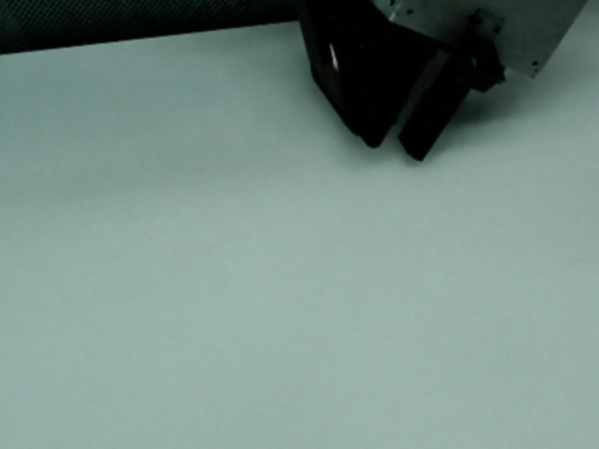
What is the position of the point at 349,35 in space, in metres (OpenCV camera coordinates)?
(0.036, -0.135, 0.668)

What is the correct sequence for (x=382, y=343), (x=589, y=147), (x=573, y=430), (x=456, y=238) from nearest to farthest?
(x=573, y=430), (x=382, y=343), (x=456, y=238), (x=589, y=147)

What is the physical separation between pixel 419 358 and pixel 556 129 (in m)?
0.244

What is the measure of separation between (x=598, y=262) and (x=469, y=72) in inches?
6.55

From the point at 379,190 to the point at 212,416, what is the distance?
0.213 m

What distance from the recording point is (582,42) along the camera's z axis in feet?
2.621

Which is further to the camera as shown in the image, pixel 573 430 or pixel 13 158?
pixel 13 158

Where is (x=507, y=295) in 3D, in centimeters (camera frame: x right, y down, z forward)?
(14.2, 4.9, 63.4)

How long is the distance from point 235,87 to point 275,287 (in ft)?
0.645

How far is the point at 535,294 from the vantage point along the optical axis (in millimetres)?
635

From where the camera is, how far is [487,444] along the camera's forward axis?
56.7 centimetres

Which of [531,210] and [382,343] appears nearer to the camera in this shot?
[382,343]

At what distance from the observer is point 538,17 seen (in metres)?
0.639

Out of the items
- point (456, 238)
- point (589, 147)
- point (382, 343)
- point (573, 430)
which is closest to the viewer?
point (573, 430)

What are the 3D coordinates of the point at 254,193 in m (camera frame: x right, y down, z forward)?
(-0.033, -0.023, 0.687)

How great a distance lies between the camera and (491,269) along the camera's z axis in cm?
64.8

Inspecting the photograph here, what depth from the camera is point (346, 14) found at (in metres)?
0.678

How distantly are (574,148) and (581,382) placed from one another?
208 millimetres

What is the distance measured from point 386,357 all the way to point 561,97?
0.291 m

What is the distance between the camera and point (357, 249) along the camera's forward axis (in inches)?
25.86

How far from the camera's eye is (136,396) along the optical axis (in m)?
0.585

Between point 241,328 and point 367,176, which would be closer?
point 241,328

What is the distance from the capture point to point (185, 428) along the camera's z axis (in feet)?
1.878
